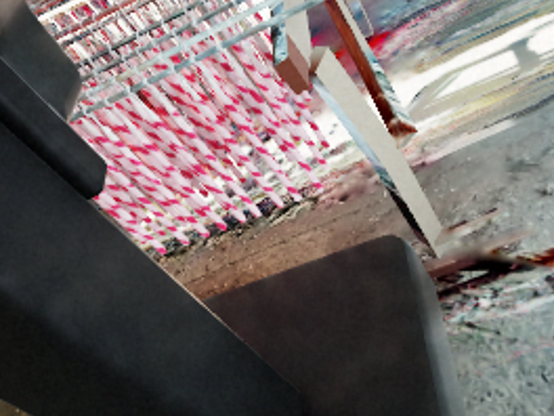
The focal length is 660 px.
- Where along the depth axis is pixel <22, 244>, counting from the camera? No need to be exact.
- 58 centimeters
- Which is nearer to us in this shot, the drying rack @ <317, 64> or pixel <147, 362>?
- pixel <147, 362>
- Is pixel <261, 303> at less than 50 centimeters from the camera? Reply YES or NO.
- NO
